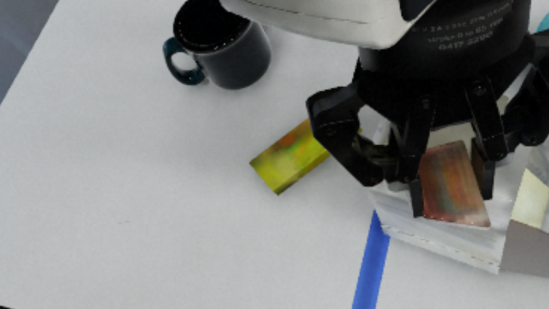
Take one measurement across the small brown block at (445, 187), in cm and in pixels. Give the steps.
True size ~ 5.3 cm
Opposite edges: (432, 146), (458, 226)
Size in pixels = sqrt((458 - 432)**2 + (226 - 146)**2) = 84 px
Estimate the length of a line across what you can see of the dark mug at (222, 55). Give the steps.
True size ~ 12.7 cm
Opposite edges: (174, 16), (255, 82)
Size in pixels = sqrt((255 - 174)**2 + (82 - 16)**2) = 104 px
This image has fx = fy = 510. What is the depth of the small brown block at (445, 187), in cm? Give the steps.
Depth = focal length * true size / size in pixels = 510 * 5.3 / 84 = 32.2 cm
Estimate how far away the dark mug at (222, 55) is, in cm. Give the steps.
Depth = focal length * true size / size in pixels = 510 * 12.7 / 104 = 62.3 cm
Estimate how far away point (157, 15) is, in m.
0.783
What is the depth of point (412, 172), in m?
0.282
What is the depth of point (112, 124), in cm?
70.8
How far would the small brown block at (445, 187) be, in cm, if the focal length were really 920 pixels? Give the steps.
Depth = focal length * true size / size in pixels = 920 * 5.3 / 84 = 58.0 cm
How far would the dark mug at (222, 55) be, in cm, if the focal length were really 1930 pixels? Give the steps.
Depth = focal length * true size / size in pixels = 1930 * 12.7 / 104 = 235.7 cm
